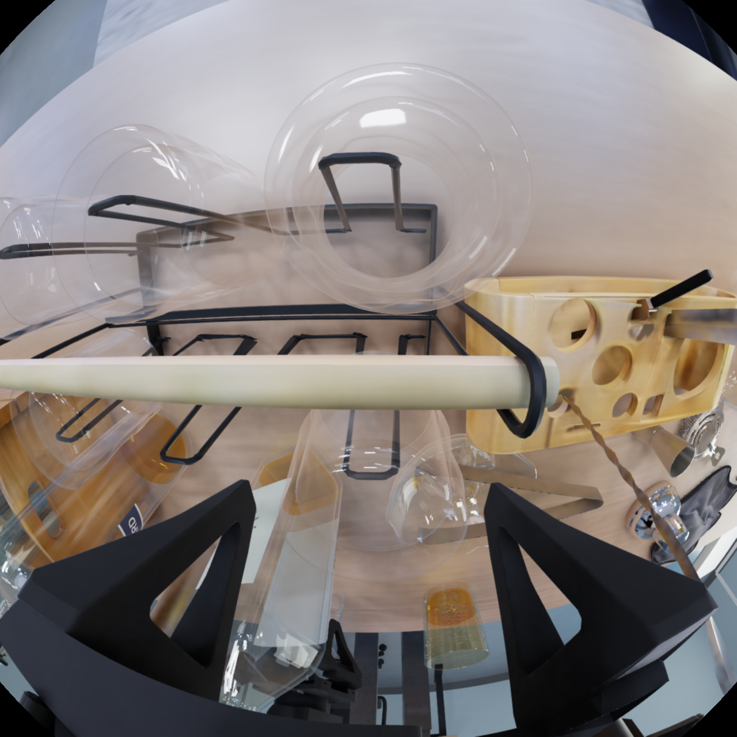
What's the range from the camera to the steel cocktail strainer at (707, 439) in m? Roughly is fine. Answer in JSON.
Answer:
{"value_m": 0.25}
Estimate the true distance between point (162, 625) and the steel cocktail strainer at (707, 439). Report lengths in m. Roughly is fine. Answer in JSON.
Answer:
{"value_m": 0.66}
Which is closest to the camera between point (463, 20) and the black wire glass rack at (186, 375)? Answer in JSON.
Answer:
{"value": "black wire glass rack at (186, 375)"}
How far does the camera sit from point (162, 625) in m? Roughly is fine. Answer in JSON.
Answer:
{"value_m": 0.22}
What distance is the clear glass at (384, 525) from the camera at in m? Roughly is fine. Answer in JSON.
Answer:
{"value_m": 0.10}
What's the distance between the clear glass at (384, 525) and the black wire glass rack at (186, 375) in m? Roughly is fine. Answer in JSON.
Answer:
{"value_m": 0.07}
From the camera, how far is point (504, 562) in m? Roughly is fine. Answer in JSON.
Answer:
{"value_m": 0.08}
Find the real distance, not the image one, between the bar spoon at (657, 519) and point (692, 214). Report lengths in m. Roughly is fine. Answer in JSON.
Answer:
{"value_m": 0.31}
